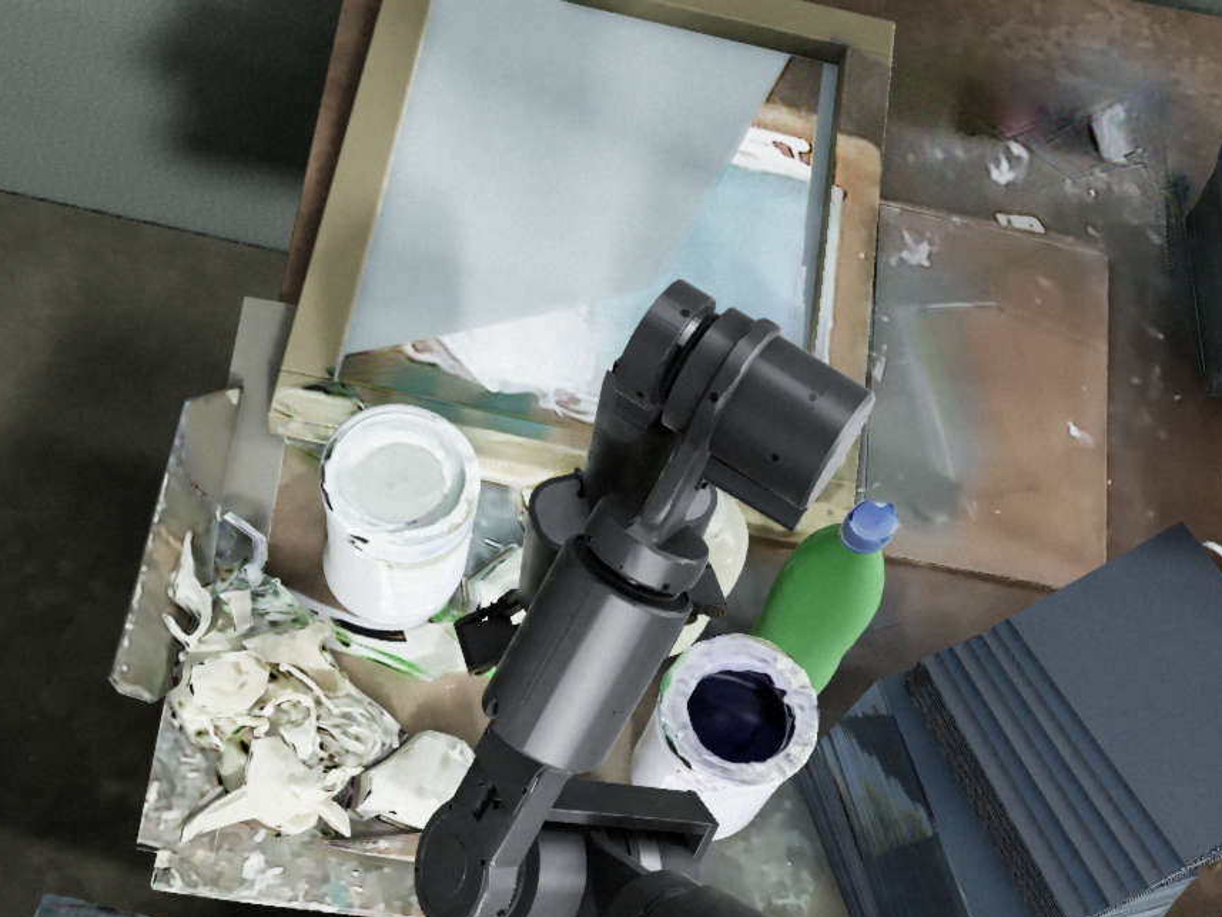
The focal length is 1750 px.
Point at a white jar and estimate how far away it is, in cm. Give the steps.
Pixel: (414, 576)
Endpoints: (326, 513), (474, 513)
Size in pixels = 474 − 326 = 148 px
Real size ≈ 10.3 cm
Distance = focal length × real size / size in pixels = 1750 × 10.3 / 148 = 121.8 cm
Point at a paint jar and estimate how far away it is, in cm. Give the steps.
Pixel: (709, 719)
Endpoints: (661, 685), (792, 774)
Size in pixels = √((792 − 661)² + (774 − 685)²) = 158 px
Real size ≈ 10.8 cm
Distance = focal length × real size / size in pixels = 1750 × 10.8 / 158 = 119.6 cm
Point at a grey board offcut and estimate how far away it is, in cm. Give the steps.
Pixel: (208, 438)
Endpoints: (148, 530), (215, 548)
Size in pixels = √((215 − 148)² + (548 − 530)²) = 69 px
Real size ≈ 5.5 cm
Distance = focal length × real size / size in pixels = 1750 × 5.5 / 69 = 139.5 cm
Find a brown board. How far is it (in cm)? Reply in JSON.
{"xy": [1010, 398], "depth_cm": 153.9}
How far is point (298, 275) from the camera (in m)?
1.48
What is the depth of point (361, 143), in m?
1.50
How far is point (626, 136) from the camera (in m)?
1.59
